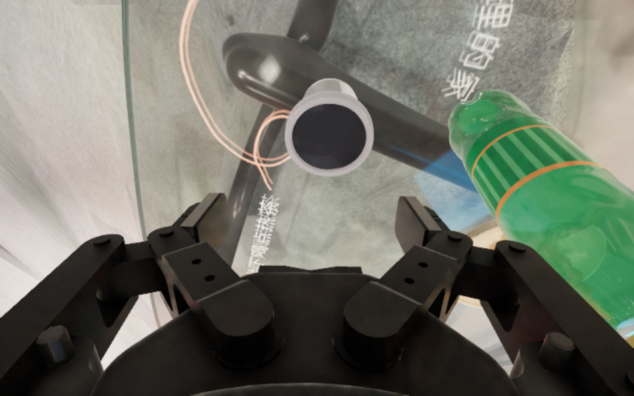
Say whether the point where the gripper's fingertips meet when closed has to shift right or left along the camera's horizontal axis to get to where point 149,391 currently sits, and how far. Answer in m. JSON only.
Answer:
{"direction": "left", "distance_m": 0.028}

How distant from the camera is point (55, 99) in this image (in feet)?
2.275

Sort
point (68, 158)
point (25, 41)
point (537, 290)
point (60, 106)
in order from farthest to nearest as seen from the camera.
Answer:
point (68, 158)
point (60, 106)
point (25, 41)
point (537, 290)

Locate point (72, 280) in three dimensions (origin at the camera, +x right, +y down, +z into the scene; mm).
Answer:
(-66, 22, 80)

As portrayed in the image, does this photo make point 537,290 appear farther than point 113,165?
No

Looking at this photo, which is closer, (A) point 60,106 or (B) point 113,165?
(A) point 60,106

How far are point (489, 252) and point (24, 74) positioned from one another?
94.3 cm

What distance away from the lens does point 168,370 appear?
5.8cm

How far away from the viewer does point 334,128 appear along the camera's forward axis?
22.9 centimetres

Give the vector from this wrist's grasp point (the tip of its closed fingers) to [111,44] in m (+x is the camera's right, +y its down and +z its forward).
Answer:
(-0.420, -0.319, 0.457)

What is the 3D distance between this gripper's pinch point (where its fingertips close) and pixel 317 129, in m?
0.095

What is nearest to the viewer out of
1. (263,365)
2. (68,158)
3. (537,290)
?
(263,365)

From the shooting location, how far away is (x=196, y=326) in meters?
0.068

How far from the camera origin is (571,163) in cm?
16.6

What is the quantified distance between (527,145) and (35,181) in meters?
1.156

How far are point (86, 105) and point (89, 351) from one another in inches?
32.97

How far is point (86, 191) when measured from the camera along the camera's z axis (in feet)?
2.872

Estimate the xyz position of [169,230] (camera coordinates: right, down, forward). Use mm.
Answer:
(-51, 11, 103)

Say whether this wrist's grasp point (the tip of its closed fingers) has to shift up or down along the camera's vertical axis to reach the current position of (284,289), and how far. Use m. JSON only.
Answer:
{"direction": "down", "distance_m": 0.020}

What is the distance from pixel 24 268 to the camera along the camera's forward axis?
1138 mm

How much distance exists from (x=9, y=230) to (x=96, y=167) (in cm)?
49.9

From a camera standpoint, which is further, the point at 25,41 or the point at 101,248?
the point at 25,41

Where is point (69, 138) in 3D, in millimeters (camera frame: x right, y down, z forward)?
(-629, -152, 759)

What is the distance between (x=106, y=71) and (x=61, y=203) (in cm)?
50.6

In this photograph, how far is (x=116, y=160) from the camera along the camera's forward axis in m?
0.799

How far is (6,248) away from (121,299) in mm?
1424

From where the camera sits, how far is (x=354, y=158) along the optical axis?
0.805 feet
